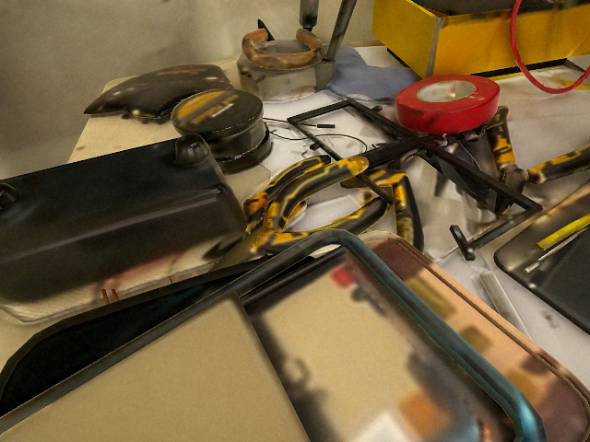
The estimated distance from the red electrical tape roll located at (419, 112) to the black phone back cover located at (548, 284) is 14.3 cm.
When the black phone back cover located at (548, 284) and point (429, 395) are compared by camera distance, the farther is the black phone back cover located at (548, 284).
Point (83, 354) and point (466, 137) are 27.0 cm apart.
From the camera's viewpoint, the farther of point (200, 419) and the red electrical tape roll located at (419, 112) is the red electrical tape roll located at (419, 112).
